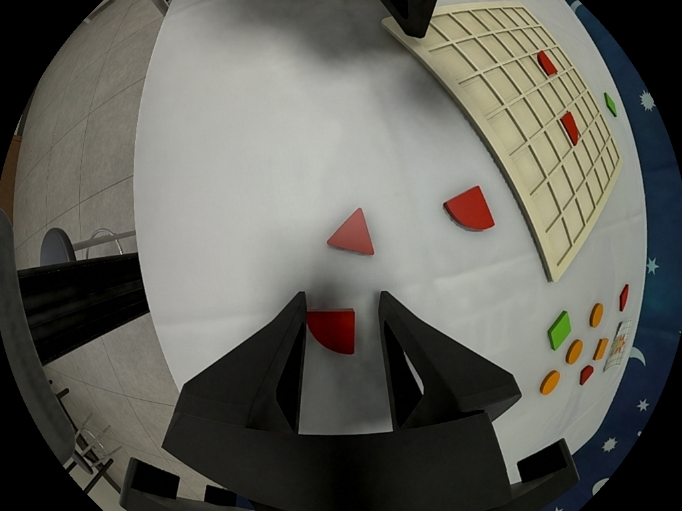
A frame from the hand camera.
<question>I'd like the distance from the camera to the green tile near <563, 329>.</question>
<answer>132 mm</answer>
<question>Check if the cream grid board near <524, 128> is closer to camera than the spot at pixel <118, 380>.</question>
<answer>yep</answer>
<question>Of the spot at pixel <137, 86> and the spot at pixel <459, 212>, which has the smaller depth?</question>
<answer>the spot at pixel <459, 212></answer>
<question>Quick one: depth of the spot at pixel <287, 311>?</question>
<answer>87 mm</answer>
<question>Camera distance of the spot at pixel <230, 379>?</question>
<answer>47 mm</answer>
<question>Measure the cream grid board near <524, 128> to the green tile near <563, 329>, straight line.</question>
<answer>162 mm</answer>
